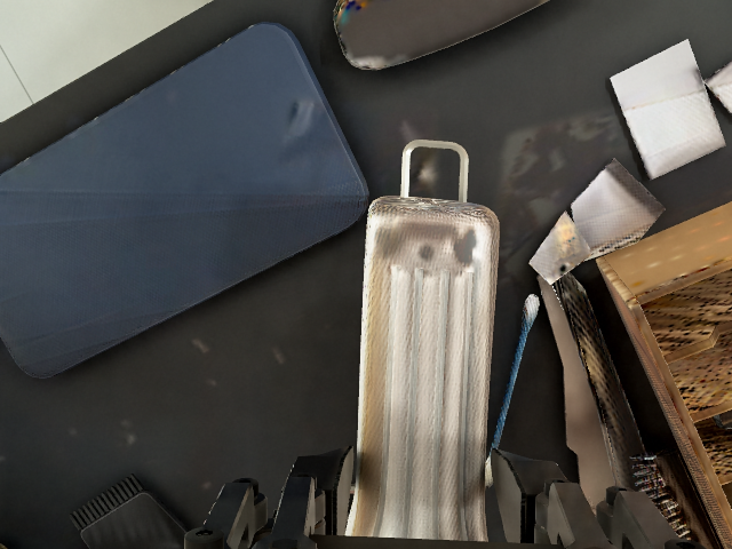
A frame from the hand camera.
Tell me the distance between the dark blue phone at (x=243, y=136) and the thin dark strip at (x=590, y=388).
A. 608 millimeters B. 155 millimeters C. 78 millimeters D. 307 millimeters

B

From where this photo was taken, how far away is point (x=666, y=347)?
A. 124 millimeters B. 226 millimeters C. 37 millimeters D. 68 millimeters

B

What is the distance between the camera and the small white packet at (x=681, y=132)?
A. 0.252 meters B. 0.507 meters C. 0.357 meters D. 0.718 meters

A

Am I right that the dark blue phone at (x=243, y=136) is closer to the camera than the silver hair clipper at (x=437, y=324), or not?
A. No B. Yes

A

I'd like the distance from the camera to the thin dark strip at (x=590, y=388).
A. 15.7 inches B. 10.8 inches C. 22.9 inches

B

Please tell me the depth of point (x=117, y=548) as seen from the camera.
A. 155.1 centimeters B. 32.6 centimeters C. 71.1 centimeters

B

